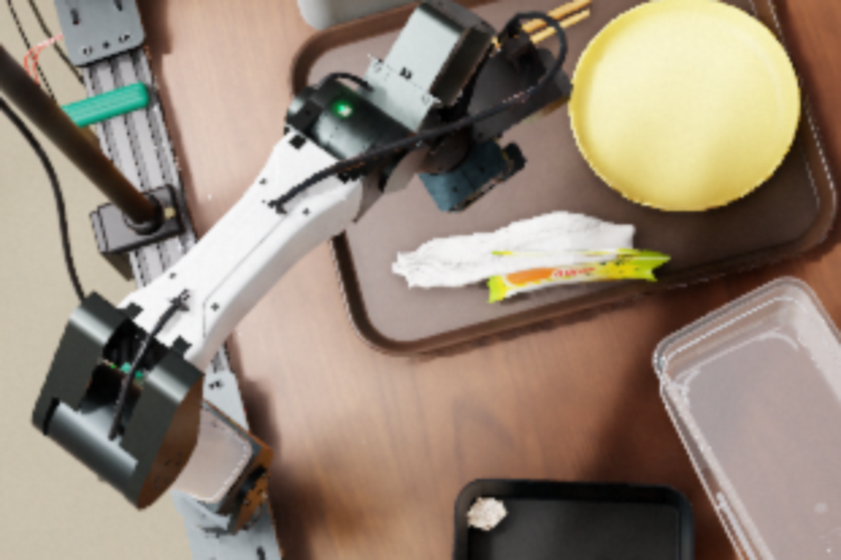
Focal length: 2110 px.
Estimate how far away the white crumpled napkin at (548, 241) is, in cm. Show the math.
Physical size ≈ 20.1 cm
Edge pixels: (392, 269), (633, 227)
Size in the image = sqrt((633 - 392)^2 + (269 - 227)^2) = 245 px
Depth = focal length * physical size / size in the image = 2110 * 20.1 / 245 = 173.1 cm
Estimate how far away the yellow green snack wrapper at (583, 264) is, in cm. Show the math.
Physical size ≈ 14.2 cm
Edge pixels: (492, 277), (667, 254)
Size in the image = sqrt((667 - 492)^2 + (277 - 254)^2) = 177 px
Depth = focal length * physical size / size in the image = 2110 * 14.2 / 177 = 169.3 cm
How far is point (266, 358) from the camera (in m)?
1.782
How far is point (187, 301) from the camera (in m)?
1.321
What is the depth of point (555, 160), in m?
1.772
